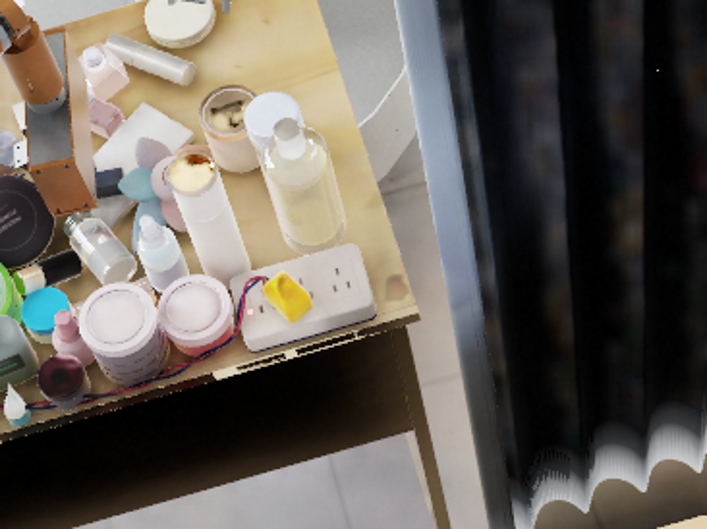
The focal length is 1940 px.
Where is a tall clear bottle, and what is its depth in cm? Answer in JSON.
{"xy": [300, 213], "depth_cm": 179.7}
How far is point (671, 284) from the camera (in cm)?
206.3
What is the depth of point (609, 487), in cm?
243.9
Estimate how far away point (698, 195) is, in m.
1.896
